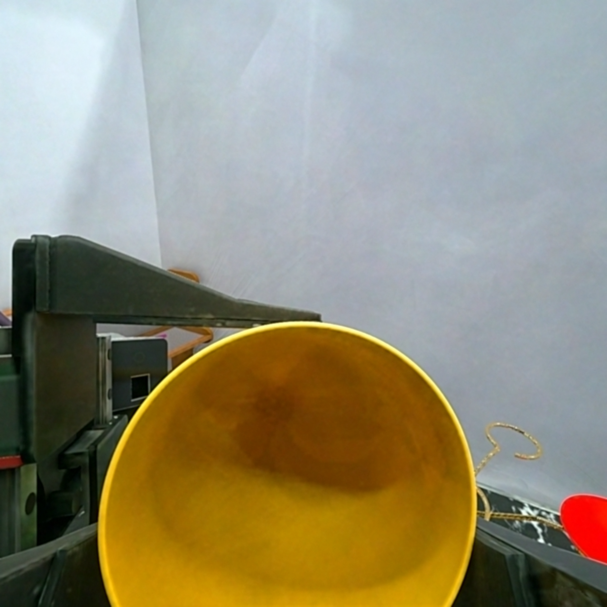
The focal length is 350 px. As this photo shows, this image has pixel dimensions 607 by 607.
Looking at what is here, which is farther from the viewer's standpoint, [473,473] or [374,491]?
[374,491]

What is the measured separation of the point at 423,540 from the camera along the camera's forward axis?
94mm

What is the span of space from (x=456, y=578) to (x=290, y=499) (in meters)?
0.08

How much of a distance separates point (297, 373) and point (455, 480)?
3.52 inches

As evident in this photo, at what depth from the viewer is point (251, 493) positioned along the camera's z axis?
14.3cm

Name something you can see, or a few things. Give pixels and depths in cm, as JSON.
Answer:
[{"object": "gold wine glass rack", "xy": [530, 456], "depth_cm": 32.0}]

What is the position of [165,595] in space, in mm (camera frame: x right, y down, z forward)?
(-33, 70, 83)

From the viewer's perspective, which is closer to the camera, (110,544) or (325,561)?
(110,544)

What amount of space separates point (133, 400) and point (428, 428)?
182 millimetres

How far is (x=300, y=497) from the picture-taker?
144 millimetres

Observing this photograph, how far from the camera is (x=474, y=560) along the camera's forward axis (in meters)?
0.08

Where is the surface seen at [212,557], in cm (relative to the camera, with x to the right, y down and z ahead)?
(-2.8, 7.9, 10.7)

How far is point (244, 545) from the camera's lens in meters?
0.12

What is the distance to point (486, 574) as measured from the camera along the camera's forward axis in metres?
0.08

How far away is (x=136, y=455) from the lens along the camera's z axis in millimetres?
83

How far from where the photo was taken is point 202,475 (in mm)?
133

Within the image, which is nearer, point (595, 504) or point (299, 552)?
point (299, 552)

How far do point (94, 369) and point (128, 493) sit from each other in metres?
0.07
